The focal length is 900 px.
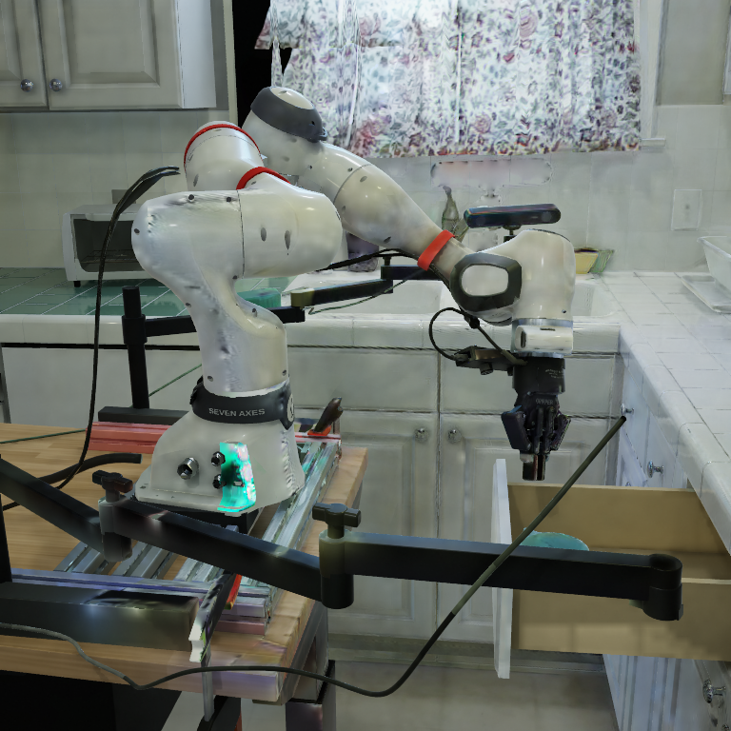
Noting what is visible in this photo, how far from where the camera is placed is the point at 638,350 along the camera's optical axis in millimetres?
1798

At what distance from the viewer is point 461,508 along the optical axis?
215.4cm

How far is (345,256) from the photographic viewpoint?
2656mm

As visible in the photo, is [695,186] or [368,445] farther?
[695,186]

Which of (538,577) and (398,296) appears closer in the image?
(538,577)

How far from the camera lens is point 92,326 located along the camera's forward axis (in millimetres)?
2114

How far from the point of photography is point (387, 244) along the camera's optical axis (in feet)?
4.647

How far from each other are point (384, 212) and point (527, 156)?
1.276 m

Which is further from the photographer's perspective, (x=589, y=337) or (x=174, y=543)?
(x=589, y=337)

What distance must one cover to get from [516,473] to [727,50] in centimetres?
124.5

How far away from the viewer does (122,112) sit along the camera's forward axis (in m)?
2.605

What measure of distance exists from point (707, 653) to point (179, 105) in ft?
5.748

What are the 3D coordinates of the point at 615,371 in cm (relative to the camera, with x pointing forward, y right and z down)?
(202.2, 56.2, 1.4)

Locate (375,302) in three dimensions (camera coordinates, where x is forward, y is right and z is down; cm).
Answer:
(251.3, 2.8, -17.7)

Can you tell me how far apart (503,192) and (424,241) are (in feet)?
3.916

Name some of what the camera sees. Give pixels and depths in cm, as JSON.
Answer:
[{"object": "drain board", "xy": [697, 283], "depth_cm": 238.5}]

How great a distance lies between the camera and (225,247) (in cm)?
106.2

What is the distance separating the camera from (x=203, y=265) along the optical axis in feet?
3.485
